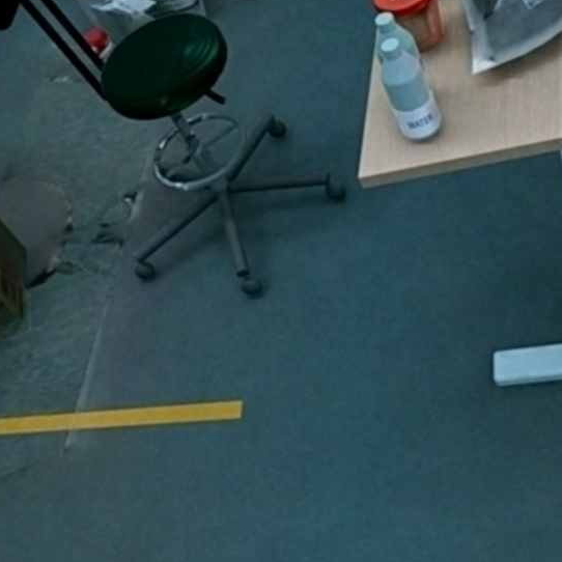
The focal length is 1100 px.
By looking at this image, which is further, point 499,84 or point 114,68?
point 114,68

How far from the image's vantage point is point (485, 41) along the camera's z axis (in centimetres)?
166.1

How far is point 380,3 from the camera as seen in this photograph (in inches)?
66.99

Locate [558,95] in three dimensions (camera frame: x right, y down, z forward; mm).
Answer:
(402, -269, 1581)

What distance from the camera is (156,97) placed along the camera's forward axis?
2.294 m

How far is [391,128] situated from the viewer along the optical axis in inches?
65.76

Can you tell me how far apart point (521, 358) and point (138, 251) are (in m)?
1.000

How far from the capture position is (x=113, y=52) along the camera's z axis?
2.441 meters

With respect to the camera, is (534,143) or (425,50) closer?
(534,143)

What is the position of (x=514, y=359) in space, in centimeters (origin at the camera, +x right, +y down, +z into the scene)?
(46.5, 15.6, 218.1)

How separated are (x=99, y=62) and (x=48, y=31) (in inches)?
6.52

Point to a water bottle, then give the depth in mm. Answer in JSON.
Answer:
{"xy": [401, 72], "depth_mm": 1533}

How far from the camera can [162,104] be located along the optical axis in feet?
7.540

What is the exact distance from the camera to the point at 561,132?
153.6 cm

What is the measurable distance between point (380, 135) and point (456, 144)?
13.0cm

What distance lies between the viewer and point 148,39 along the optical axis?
95.25 inches

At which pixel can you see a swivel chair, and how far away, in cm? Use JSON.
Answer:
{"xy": [187, 49], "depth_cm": 234.5}

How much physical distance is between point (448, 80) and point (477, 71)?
6.7cm
